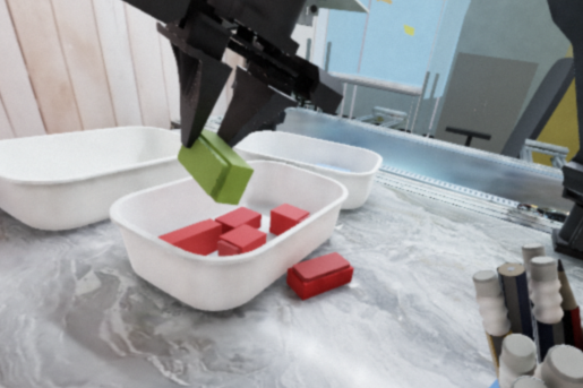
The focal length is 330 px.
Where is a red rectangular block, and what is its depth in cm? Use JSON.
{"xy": [322, 281], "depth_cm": 32.7}
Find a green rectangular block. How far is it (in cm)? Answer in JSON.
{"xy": [208, 162], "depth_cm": 23.6}
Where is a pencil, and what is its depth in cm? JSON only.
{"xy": [515, 283], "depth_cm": 9.6}
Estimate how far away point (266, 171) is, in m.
0.471
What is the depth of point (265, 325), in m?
0.288
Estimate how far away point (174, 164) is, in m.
0.442
